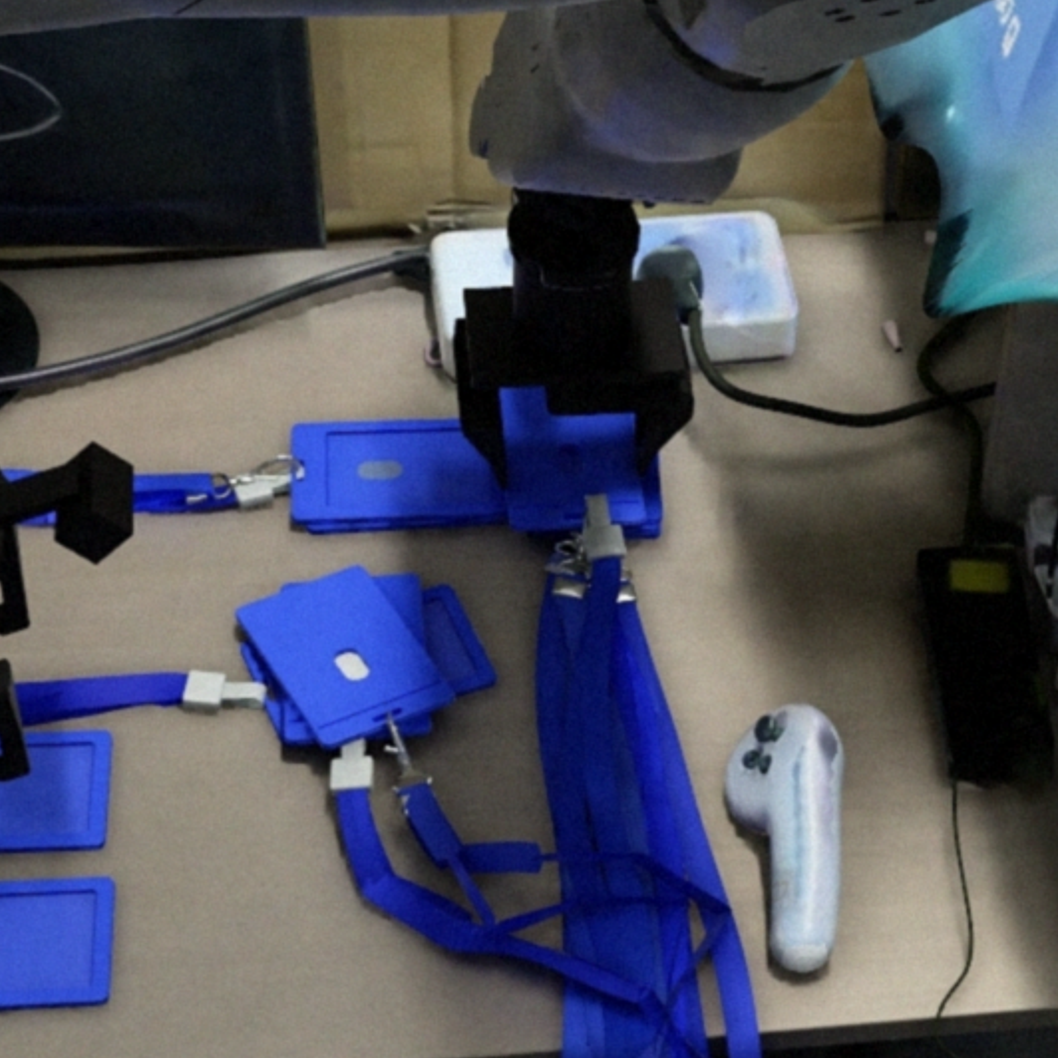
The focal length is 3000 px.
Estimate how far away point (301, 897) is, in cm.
138.2
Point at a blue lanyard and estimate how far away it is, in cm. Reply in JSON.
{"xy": [396, 897], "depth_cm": 137.5}
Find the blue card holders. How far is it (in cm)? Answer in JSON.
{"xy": [362, 669], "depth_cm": 144.8}
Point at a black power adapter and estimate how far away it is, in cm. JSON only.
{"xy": [957, 609], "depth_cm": 147.4}
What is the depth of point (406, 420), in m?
1.565
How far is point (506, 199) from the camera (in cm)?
164.9
